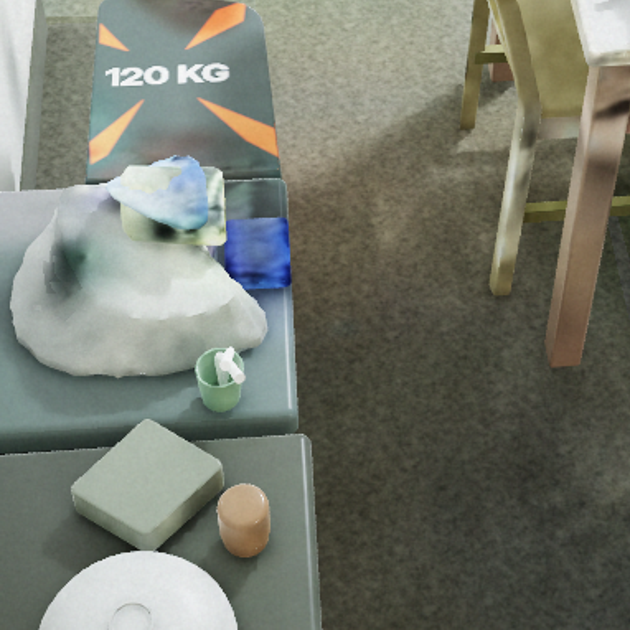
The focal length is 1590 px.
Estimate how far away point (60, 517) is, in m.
1.896
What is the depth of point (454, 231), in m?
2.772
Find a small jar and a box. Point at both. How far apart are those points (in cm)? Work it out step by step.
Small jar: at (246, 540), depth ≈ 182.9 cm
Box: at (132, 510), depth ≈ 184.9 cm
Gap in the image plane ≈ 13.8 cm
Depth gap = 184.9 - 182.9 = 2.0 cm
Distance = √(gap in the image plane² + depth gap²) = √(13.8² + 2.0²) = 13.9 cm
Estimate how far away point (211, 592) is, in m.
1.787
